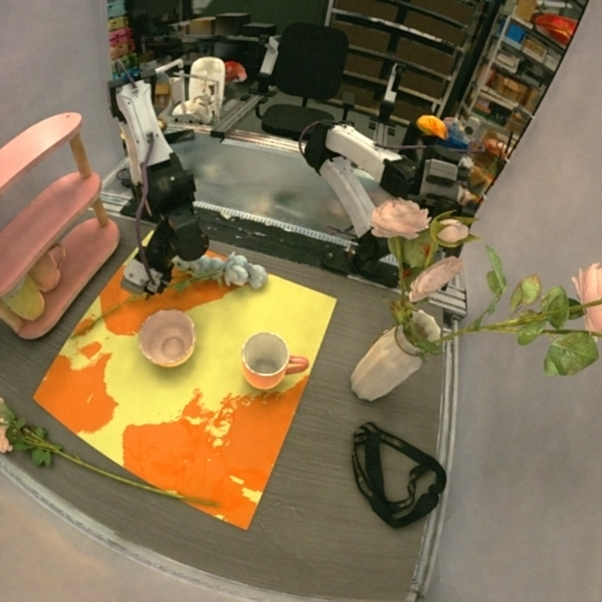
[request] Which one is farther, camera-wise: the pink tiered rack seen at x=52, y=207 or the pale pink rose stem seen at x=423, y=282?
[reply] the pink tiered rack
[request] The mug seen at x=262, y=365 or the white vase seen at x=386, y=360: which one is nearer the camera?
[reply] the white vase
[request] Which has the lower depth value, the blue flower stem seen at x=196, y=267 or pixel x=306, y=417?
[reply] pixel x=306, y=417
